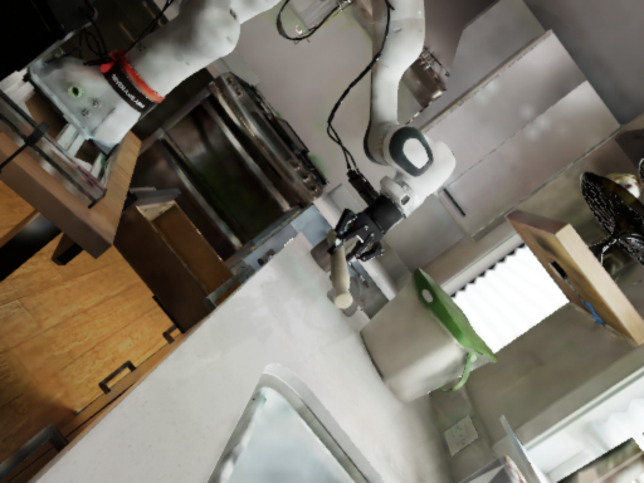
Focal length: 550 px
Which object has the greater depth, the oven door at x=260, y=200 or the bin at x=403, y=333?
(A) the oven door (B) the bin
(A)
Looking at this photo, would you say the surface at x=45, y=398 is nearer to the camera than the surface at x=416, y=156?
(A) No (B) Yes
(A)
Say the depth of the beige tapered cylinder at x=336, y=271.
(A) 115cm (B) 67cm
(A)
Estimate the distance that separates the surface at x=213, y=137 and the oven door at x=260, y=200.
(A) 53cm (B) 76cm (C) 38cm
(C)
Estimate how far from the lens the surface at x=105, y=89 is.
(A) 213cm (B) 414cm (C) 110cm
(C)
